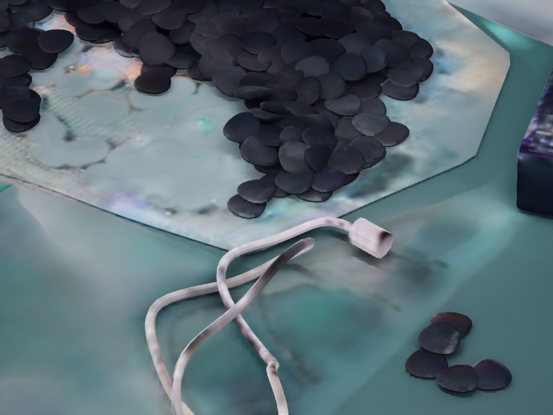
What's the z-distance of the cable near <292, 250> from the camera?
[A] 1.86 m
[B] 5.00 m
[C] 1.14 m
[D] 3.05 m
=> [C] 1.14 m
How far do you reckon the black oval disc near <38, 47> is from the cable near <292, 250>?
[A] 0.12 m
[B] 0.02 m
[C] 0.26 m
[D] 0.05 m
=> [C] 0.26 m
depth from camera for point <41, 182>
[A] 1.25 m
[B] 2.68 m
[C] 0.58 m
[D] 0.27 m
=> [A] 1.25 m
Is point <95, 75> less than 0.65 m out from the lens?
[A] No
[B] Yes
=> [A] No
